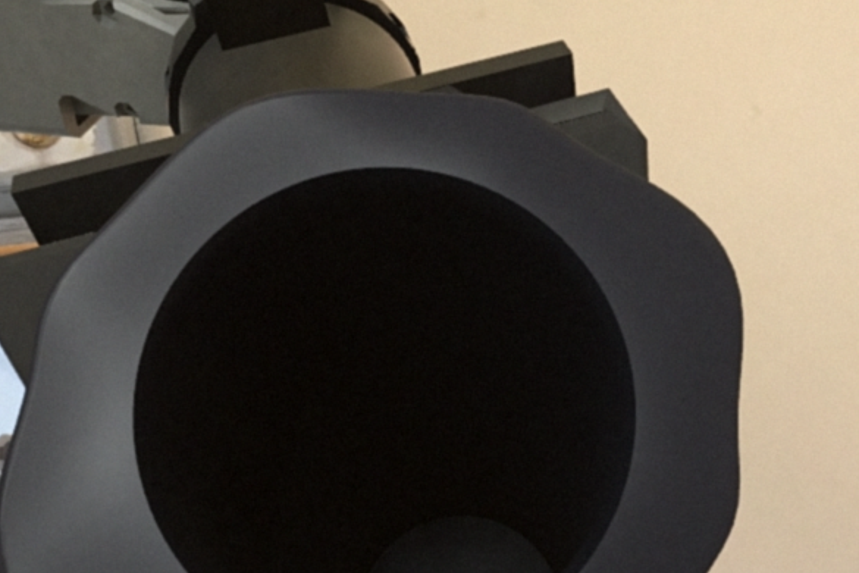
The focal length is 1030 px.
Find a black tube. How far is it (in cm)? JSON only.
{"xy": [344, 382], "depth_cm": 9.7}
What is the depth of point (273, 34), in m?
0.187
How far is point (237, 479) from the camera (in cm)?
8.5
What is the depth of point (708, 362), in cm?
7.0
